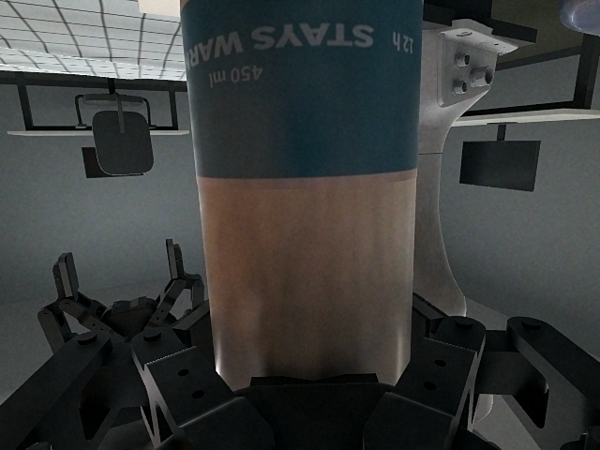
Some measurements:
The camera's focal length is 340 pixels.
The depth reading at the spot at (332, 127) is 7 centimetres.
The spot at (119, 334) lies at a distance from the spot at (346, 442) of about 34 centimetres.
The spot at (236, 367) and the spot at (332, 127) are 7 centimetres apart.
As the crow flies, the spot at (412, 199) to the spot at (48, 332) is 36 centimetres.
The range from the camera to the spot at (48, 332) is 32 centimetres.
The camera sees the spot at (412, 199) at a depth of 9 centimetres.
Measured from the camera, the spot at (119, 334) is 34 centimetres away.
